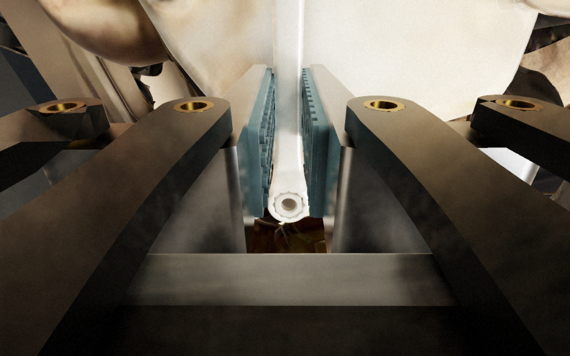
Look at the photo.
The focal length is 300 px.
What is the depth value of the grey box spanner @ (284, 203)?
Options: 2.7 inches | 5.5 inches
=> 5.5 inches
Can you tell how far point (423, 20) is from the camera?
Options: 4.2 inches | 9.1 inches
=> 4.2 inches
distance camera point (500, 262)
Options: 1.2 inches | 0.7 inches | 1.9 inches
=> 0.7 inches
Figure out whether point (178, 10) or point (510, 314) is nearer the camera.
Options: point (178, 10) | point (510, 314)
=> point (510, 314)
